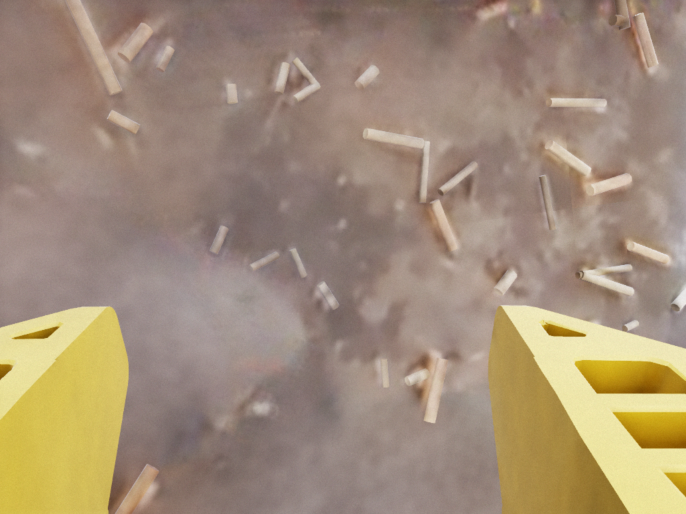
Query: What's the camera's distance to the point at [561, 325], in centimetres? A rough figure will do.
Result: 9 centimetres
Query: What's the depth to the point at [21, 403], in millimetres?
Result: 70 millimetres
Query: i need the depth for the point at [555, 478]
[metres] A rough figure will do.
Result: 0.07 metres
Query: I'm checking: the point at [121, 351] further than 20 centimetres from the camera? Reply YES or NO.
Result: NO
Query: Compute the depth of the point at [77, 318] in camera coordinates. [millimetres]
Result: 92 millimetres
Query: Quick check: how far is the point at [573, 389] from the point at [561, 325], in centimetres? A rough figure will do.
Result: 2 centimetres
